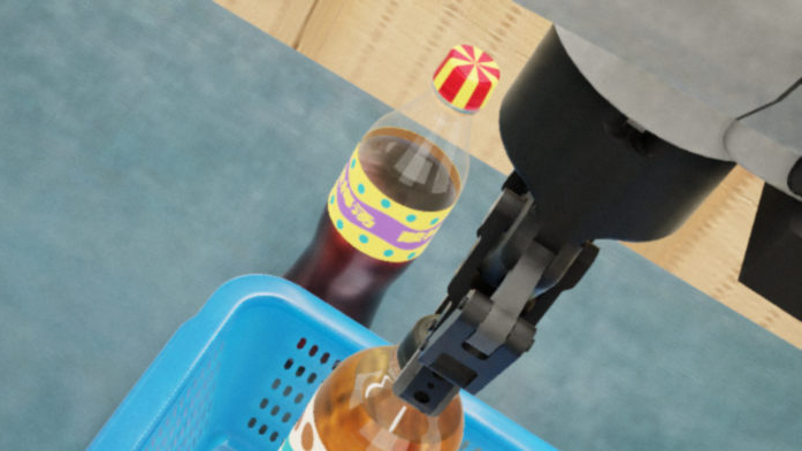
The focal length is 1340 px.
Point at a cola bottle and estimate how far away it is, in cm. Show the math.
Location: (413, 197)
Opposite edges: (342, 170), (439, 227)
Size in the image = sqrt((439 - 342)**2 + (227 - 170)**2) = 113 px
Actual size ~ 6.2 cm
Distance = focal length * actual size / size in the image = 1340 * 6.2 / 113 = 73.5 cm
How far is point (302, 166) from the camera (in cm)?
95.6
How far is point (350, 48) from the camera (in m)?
1.690
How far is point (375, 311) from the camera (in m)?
0.810
